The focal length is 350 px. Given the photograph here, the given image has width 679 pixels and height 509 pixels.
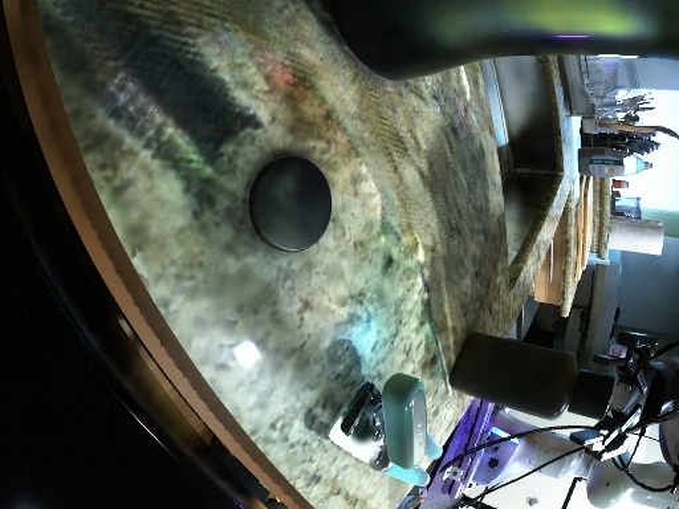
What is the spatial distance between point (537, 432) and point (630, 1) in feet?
2.69

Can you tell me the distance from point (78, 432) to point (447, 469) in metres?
0.82

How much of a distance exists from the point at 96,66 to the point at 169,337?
0.422 ft

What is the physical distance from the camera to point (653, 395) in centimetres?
26.4

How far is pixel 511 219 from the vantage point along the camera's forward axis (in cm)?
64.1

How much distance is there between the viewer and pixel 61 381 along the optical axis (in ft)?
0.30

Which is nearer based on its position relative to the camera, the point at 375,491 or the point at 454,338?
the point at 375,491

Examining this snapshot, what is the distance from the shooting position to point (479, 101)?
0.33m

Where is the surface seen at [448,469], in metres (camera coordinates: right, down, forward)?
(0.261, 0.514, 0.701)

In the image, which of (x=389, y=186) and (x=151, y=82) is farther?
(x=389, y=186)

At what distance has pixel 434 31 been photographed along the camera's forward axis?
0.15m

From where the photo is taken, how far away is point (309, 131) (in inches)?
7.09

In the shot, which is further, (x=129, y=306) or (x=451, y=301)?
(x=451, y=301)

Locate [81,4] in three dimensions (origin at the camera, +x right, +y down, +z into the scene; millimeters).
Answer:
(-102, -99, 87)

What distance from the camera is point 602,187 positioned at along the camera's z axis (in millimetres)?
1230

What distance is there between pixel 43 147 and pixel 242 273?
11.0 cm

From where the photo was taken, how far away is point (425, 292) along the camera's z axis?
11.24 inches
